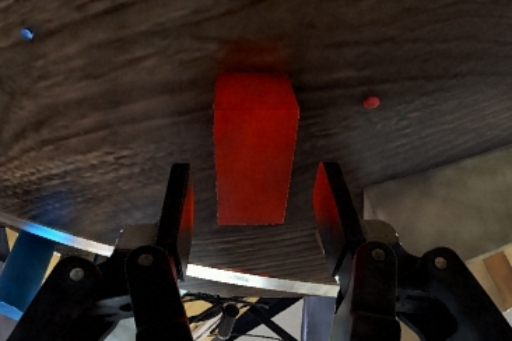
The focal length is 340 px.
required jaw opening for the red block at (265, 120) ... 2.9 cm
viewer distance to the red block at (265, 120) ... 11.4 cm
